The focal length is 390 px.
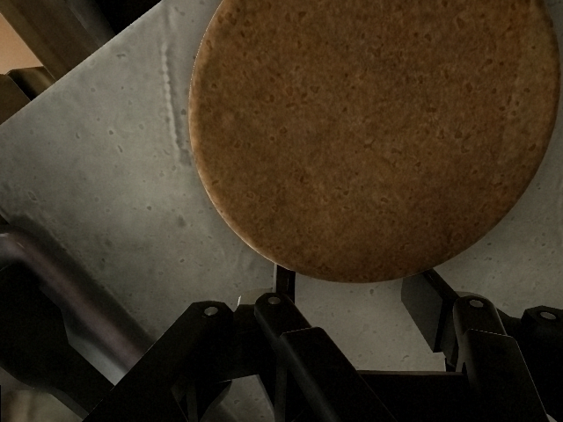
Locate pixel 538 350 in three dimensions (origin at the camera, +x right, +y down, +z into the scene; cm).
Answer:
(7.4, 4.0, 11.3)

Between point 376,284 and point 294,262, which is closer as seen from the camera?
point 294,262

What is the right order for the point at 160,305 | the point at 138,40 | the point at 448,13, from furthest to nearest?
the point at 160,305, the point at 138,40, the point at 448,13

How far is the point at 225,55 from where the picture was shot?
11.3cm

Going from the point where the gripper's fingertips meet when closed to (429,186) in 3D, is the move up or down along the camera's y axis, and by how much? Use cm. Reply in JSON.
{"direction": "up", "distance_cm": 3.5}

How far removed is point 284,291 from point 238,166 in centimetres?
4.4

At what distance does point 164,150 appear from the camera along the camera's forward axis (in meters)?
0.155

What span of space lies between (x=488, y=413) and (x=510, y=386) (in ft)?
0.035

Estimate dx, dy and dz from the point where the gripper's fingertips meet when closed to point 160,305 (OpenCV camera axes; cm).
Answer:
(-8.5, 1.8, 1.6)

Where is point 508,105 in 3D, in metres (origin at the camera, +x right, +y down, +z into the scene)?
(0.069, -0.032, 0.119)

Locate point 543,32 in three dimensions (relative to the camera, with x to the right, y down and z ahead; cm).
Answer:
(7.5, -5.1, 11.1)

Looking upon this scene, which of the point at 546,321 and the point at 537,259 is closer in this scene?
the point at 546,321

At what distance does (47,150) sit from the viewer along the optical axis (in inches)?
6.09

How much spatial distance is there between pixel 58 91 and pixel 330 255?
0.386 ft

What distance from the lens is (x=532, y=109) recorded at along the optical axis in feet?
0.393

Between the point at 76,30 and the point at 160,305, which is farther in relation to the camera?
the point at 76,30

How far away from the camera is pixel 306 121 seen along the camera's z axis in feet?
0.397

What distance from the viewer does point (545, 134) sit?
4.84 inches

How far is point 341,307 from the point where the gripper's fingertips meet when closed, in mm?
25

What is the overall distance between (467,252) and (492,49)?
9.2 cm

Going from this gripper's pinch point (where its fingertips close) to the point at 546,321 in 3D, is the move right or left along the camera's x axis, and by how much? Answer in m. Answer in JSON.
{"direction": "right", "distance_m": 0.049}

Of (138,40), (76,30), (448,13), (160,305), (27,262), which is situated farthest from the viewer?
(76,30)

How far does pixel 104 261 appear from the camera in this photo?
0.175 metres

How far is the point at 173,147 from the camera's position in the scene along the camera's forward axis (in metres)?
0.154

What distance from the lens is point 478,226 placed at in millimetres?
136

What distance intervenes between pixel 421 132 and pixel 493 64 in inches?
1.06

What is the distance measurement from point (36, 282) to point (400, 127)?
0.526 feet
